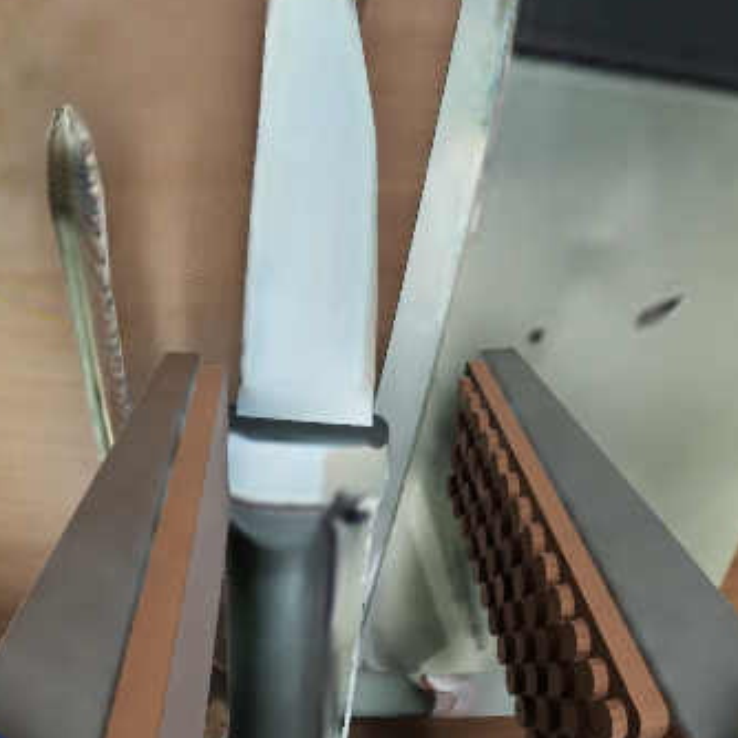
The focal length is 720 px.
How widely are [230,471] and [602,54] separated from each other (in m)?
0.068

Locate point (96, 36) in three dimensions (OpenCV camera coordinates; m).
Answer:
(-0.033, -0.039, 0.074)

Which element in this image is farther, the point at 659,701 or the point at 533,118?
the point at 533,118

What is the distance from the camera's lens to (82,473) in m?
0.101

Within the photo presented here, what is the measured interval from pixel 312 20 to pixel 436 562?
7.9 centimetres

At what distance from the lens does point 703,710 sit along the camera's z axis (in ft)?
0.128

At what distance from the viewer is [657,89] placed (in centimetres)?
7.9

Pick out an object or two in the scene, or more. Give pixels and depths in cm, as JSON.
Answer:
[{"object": "black handled knife", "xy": [332, 467], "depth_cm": 8.6}]

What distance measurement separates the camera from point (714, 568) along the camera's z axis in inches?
4.67

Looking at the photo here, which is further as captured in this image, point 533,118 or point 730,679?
point 533,118

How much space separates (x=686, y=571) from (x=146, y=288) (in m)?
0.070

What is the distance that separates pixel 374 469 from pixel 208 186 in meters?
0.040

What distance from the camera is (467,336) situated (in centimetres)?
9.1

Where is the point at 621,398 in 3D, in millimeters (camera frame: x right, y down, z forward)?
(36, 6, 99)

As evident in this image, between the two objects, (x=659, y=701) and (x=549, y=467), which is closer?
(x=659, y=701)

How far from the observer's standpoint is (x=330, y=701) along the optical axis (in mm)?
106

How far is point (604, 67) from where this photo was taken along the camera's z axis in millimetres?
78

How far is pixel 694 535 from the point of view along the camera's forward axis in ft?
0.373
